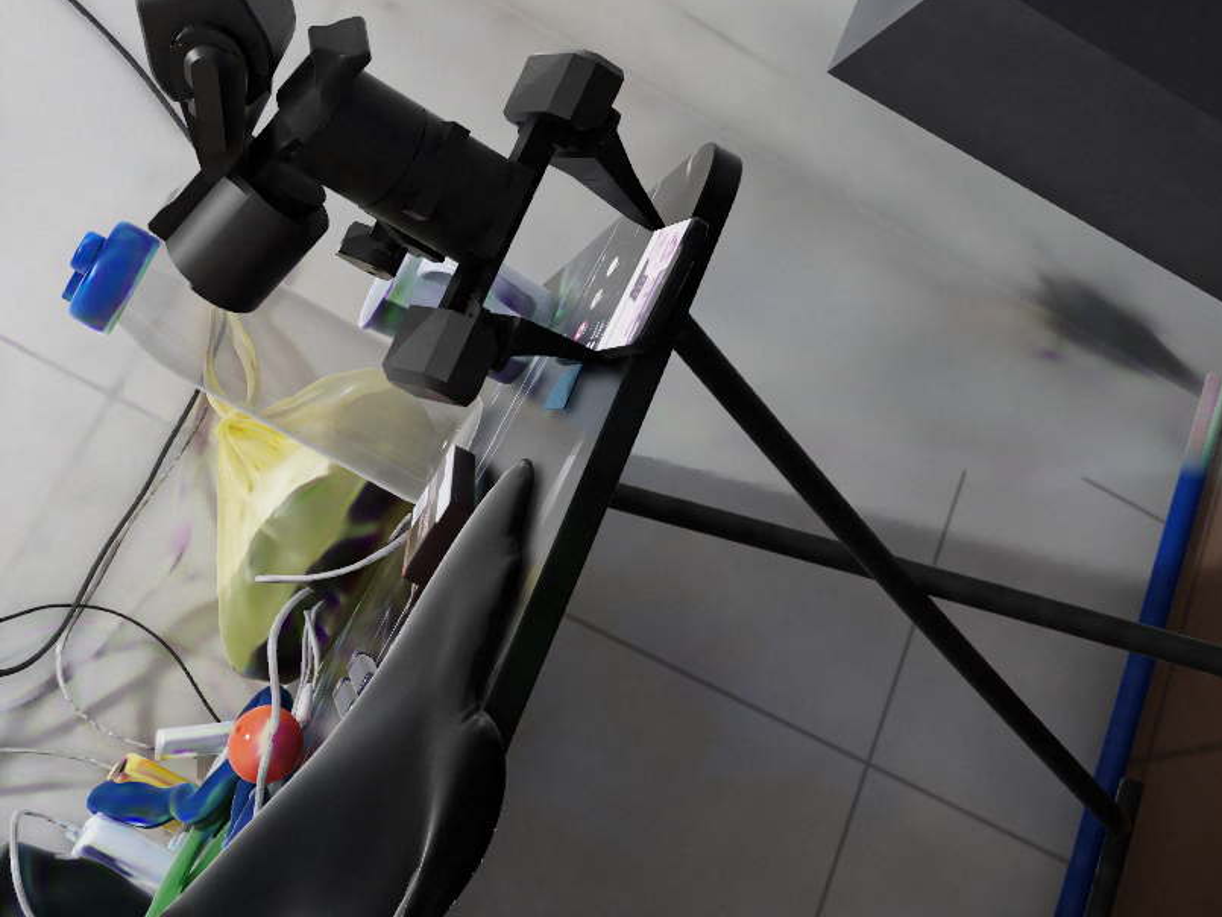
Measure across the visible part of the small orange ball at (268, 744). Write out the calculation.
True size ≈ 4.4 cm
Edges: (227, 744), (303, 744)
Size in pixels = 303 − 227 = 76 px
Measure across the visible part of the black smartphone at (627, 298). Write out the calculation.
True size ≈ 7.3 cm
Edges: (600, 355), (663, 227)
Size in pixels = √((663 − 600)² + (355 − 227)²) = 143 px
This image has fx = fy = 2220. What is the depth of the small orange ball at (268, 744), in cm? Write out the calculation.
Depth = focal length × true size / size in pixels = 2220 × 4.4 / 76 = 128.5 cm
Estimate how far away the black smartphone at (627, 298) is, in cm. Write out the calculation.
Depth = focal length × true size / size in pixels = 2220 × 7.3 / 143 = 113.3 cm
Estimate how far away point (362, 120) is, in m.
1.027
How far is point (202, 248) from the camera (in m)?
1.048
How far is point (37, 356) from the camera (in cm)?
156.4
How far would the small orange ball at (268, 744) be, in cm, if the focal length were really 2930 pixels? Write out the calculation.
Depth = focal length × true size / size in pixels = 2930 × 4.4 / 76 = 169.6 cm
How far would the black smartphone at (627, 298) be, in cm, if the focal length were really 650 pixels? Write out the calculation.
Depth = focal length × true size / size in pixels = 650 × 7.3 / 143 = 33.2 cm
